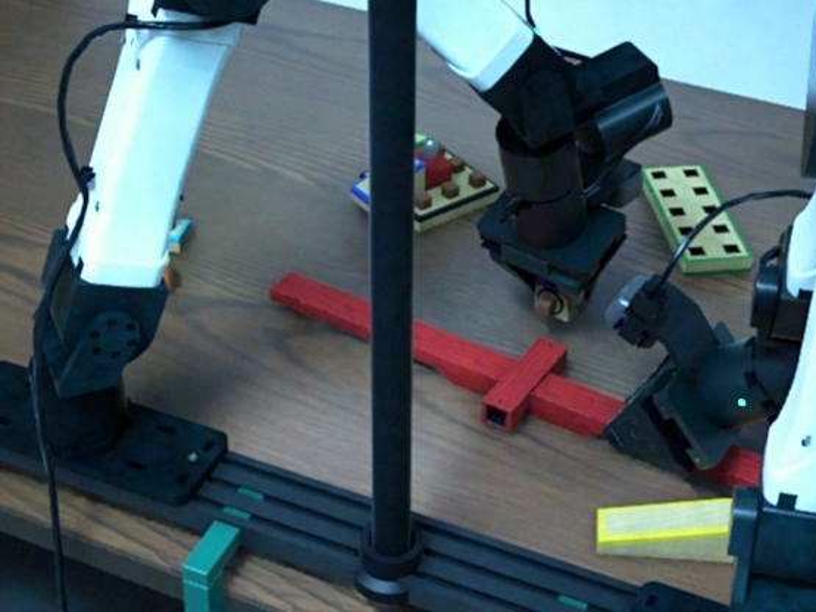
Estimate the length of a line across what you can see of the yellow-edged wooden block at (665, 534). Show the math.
True span ≈ 3.8 cm
Edges: (665, 503), (665, 557)
Span in pixels = 557 - 503 = 54 px
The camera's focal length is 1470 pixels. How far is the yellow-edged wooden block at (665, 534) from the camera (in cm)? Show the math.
Depth = focal length × true span / span in pixels = 1470 × 3.8 / 54 = 103.4 cm
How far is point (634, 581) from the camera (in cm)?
100.6
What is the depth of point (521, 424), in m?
1.134
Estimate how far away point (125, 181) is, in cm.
91.7
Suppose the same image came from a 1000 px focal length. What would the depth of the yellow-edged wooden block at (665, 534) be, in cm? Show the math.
Depth = focal length × true span / span in pixels = 1000 × 3.8 / 54 = 70.4 cm
